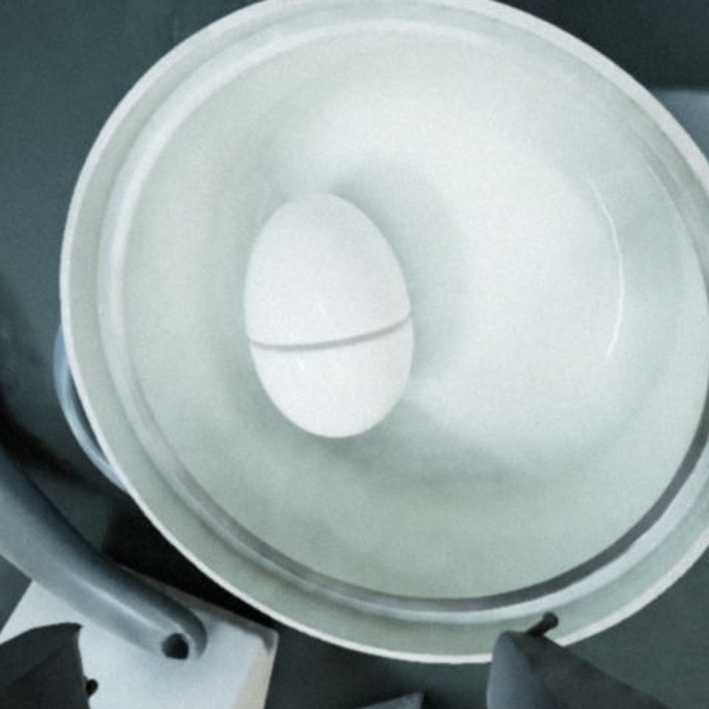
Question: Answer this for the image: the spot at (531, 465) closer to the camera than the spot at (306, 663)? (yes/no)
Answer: Yes

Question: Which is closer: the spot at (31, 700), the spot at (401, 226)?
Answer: The spot at (31, 700)

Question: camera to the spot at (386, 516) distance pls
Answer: ~6.5 inches

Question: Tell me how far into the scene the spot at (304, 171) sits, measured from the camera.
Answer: ~6.3 inches

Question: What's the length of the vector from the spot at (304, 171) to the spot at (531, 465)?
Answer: ~3.5 inches

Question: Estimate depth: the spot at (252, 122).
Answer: ~5.6 inches

